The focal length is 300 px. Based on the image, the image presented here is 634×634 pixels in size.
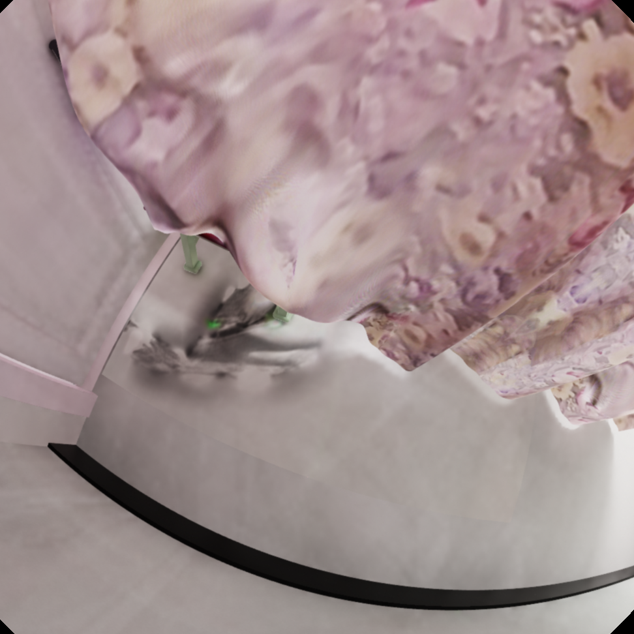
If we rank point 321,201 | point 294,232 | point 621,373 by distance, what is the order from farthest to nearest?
point 621,373 > point 294,232 > point 321,201

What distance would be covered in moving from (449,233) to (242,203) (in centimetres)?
25.6

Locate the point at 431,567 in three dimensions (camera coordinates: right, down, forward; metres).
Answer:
(0.256, 0.554, 0.468)

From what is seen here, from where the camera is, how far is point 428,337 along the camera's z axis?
0.481m

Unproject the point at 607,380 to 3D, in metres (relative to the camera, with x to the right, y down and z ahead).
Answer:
(0.668, 0.146, 0.447)

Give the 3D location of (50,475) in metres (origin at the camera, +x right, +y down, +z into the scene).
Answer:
(-0.455, 0.274, 0.316)

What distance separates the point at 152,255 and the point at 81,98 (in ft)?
1.406

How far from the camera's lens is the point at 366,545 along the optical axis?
1.602ft

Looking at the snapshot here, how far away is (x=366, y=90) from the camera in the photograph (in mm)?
225

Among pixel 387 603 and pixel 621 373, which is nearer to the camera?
pixel 387 603

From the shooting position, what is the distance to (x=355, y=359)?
64.7cm

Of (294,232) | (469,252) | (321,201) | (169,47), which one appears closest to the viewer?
(169,47)

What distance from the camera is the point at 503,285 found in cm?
29.7

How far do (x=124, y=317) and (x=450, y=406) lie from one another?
793 mm

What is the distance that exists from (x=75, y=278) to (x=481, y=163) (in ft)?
1.998

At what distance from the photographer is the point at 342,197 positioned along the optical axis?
12.82 inches

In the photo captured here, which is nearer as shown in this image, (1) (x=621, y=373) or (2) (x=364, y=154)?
(2) (x=364, y=154)

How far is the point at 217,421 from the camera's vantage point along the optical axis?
0.568 m

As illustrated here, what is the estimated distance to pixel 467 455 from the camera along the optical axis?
576mm

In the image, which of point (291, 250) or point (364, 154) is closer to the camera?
point (364, 154)

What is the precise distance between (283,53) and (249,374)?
1.843ft

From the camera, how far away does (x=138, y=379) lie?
581 millimetres

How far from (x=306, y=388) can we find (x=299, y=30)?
59.4 centimetres
